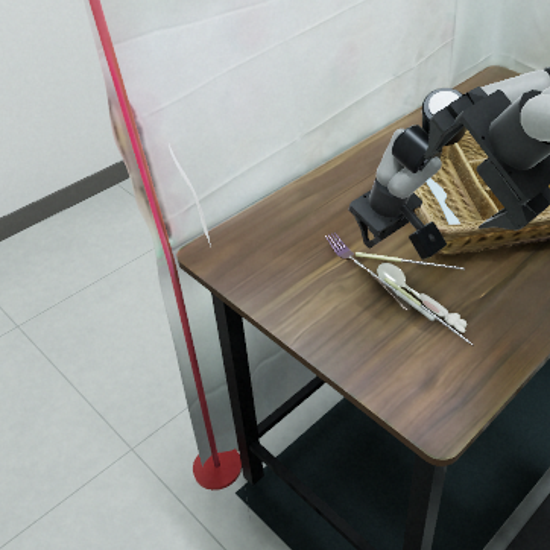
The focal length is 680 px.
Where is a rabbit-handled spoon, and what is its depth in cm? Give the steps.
Location: (388, 269)
Edge pixels: (378, 265), (466, 325)
Size in pixels = √((466 − 378)² + (325 − 265)²) = 107 px
Physical size ≈ 18.2 cm
Distance = focal length × physical size ÷ size in pixels = 680 × 18.2 ÷ 107 = 115.7 cm
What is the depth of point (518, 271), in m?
1.159
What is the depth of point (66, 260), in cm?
225.3
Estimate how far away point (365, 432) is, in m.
1.766
